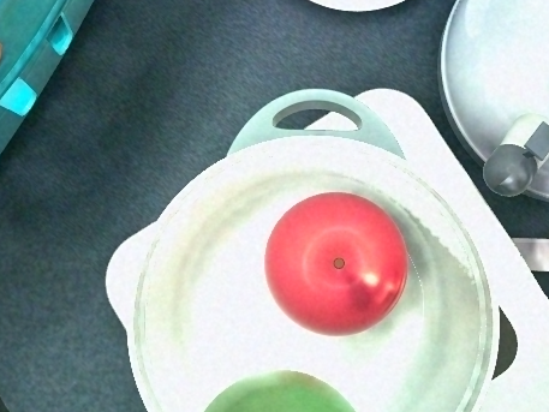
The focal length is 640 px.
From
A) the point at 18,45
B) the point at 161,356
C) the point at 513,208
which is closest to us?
the point at 18,45

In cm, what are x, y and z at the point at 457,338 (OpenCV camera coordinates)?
(6.6, 4.7, 22.7)

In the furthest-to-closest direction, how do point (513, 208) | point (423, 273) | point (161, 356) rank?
point (513, 208) → point (423, 273) → point (161, 356)

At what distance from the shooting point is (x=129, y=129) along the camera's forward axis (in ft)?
0.990

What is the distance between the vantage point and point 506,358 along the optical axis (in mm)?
251

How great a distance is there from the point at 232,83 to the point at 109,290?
0.111m

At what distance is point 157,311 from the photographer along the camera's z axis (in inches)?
8.81

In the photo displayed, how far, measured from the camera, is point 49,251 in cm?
29.8

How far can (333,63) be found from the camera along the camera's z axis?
0.986 ft

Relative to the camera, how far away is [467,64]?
0.857 ft

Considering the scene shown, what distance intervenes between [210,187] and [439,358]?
4.27 inches

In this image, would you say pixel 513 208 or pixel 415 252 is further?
pixel 513 208

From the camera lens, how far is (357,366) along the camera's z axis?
9.87 inches

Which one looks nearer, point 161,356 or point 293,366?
point 161,356

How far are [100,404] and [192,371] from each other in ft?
0.227

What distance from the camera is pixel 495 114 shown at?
25.5 centimetres

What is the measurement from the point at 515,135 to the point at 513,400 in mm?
105

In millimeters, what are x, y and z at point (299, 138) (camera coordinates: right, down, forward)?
(8, -22, 205)

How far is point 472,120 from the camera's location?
0.269 m

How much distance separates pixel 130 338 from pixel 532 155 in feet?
0.493

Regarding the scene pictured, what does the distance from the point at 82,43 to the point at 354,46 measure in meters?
0.130

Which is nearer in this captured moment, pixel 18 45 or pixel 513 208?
pixel 18 45

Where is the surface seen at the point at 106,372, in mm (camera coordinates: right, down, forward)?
(-76, 75, 292)
